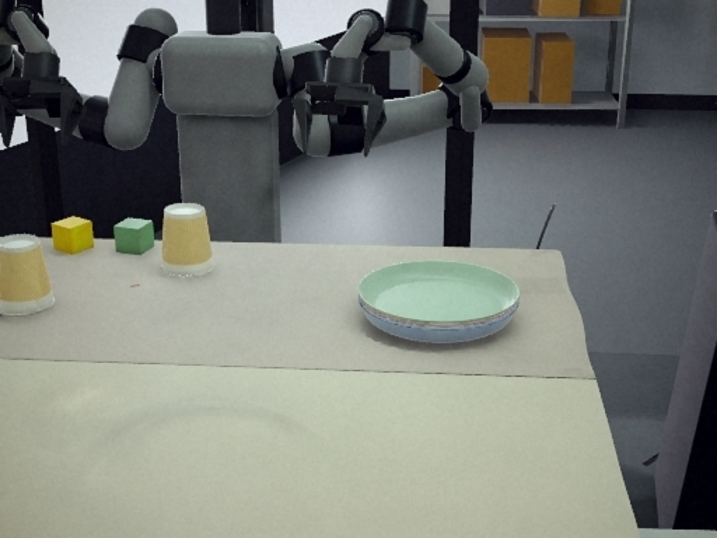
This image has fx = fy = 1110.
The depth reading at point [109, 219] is 370 centimeters.
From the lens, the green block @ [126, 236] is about 151 centimeters away.
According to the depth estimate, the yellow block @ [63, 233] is 151 centimeters from the camera.
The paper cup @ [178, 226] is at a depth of 142 centimeters.
